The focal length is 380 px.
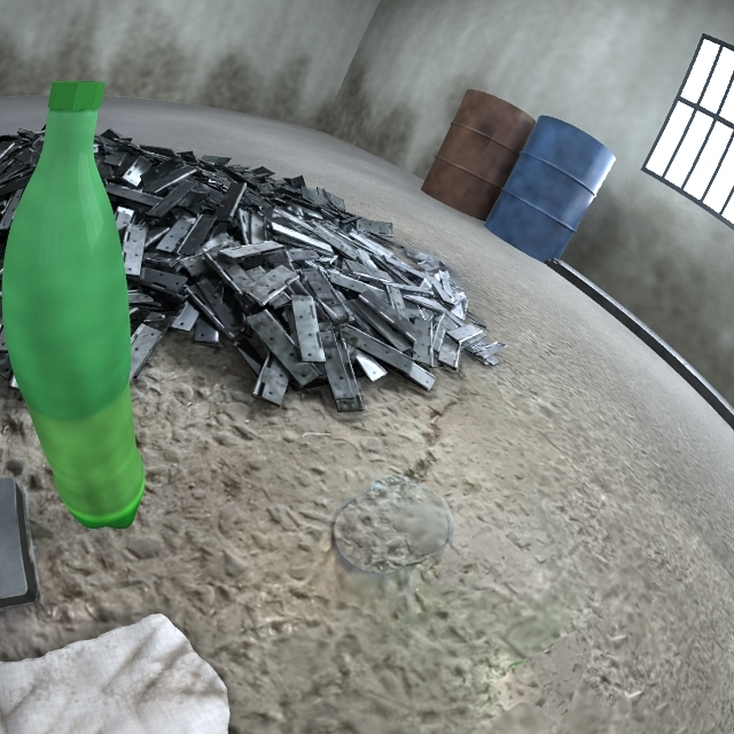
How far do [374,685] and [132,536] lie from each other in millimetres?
233

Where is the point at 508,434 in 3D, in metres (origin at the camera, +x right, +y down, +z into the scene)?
(0.225, 0.108, 0.566)

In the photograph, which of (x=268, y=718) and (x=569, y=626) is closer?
(x=268, y=718)

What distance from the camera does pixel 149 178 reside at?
0.58 metres

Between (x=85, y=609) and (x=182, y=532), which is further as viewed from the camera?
(x=182, y=532)

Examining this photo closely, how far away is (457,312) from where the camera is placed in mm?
852

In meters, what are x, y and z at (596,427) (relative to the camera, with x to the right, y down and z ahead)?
(0.494, 0.132, 0.702)

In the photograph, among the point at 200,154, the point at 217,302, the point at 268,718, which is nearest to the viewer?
the point at 268,718

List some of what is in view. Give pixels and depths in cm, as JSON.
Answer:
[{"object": "hinge", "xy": [265, 282], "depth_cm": 52.9}, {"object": "green bottle", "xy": [48, 320], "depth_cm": 12.3}]

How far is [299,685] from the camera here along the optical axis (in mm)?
212

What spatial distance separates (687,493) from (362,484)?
0.82 m

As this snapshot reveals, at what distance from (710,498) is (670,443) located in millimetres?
207

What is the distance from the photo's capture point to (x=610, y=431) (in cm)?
71.2

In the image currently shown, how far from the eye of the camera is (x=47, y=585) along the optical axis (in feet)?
0.60

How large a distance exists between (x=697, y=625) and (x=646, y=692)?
0.699ft

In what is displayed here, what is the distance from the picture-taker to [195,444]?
0.35 m

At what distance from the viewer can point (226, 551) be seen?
28.2 cm

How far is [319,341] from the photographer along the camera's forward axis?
500 millimetres
